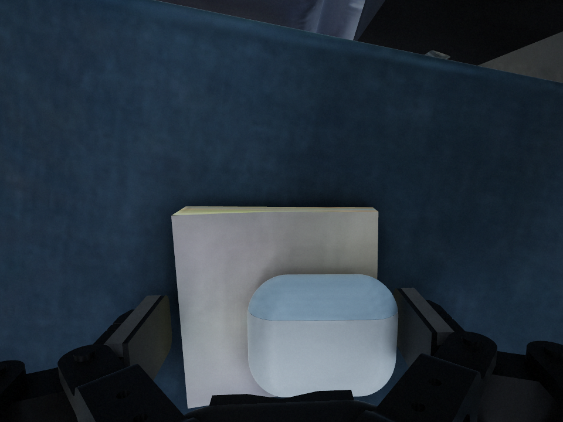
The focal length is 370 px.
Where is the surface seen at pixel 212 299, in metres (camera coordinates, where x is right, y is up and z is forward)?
(-0.025, -0.033, 0.139)

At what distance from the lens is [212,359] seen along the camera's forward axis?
0.468 ft

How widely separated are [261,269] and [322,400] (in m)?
0.065

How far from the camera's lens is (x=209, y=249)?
0.444 ft

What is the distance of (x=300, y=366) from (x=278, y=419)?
0.179ft

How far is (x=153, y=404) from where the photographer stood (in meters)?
0.071

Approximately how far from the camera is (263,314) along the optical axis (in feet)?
0.411

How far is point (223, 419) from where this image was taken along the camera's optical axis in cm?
7.5

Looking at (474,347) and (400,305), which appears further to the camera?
(400,305)

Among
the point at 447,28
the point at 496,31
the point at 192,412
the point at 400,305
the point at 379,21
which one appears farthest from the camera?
the point at 379,21

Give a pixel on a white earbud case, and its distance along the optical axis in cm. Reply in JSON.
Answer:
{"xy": [302, 333], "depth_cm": 12.5}

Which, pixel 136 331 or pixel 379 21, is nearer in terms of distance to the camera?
pixel 136 331

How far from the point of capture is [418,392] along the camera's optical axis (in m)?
0.071

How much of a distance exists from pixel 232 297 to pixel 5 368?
6.8cm

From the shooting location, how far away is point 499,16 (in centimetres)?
30.6

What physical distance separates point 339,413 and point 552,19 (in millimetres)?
347

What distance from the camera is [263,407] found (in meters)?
0.078

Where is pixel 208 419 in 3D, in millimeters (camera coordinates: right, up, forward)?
(-14, -41, 75)
